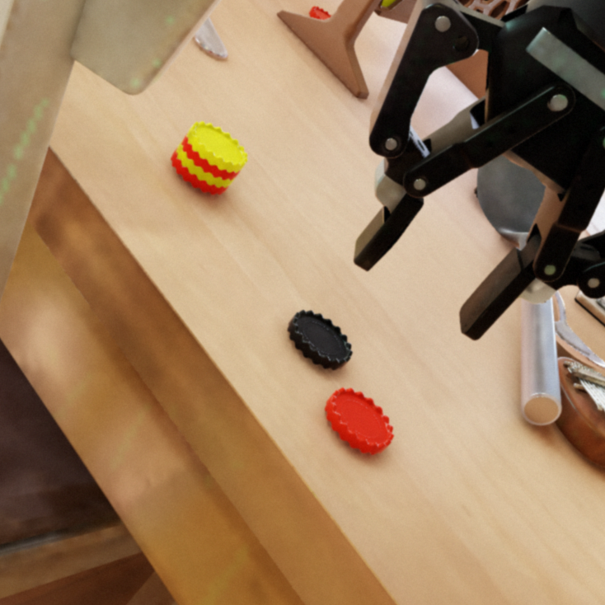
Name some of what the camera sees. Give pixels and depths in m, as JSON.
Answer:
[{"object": "spatula", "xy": [545, 376], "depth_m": 0.531}, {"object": "red disc", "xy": [344, 415], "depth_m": 0.423}, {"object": "black disc", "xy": [303, 333], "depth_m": 0.452}, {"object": "brown rounded gadget", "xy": [583, 412], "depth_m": 0.537}]

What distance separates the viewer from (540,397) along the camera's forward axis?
0.52m

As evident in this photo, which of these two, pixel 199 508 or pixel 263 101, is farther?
pixel 263 101

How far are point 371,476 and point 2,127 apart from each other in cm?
19.5

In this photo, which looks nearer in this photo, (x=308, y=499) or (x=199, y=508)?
(x=308, y=499)

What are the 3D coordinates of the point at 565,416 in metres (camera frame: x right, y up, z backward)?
(0.143, -0.062, -0.541)

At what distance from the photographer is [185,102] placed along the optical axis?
0.57 metres

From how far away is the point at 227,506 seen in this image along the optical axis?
429 mm

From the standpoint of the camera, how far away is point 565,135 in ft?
1.19

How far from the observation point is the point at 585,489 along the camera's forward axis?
513mm

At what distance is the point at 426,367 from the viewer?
50.9 centimetres

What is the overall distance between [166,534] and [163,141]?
0.652 feet

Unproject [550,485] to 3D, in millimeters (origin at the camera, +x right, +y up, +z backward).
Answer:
(123, -90, -494)

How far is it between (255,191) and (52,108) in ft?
0.62

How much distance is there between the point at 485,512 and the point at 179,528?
135mm

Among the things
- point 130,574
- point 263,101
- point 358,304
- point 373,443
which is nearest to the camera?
point 373,443

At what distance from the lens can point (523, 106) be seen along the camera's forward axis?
352 mm

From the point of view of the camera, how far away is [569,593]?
0.43 m
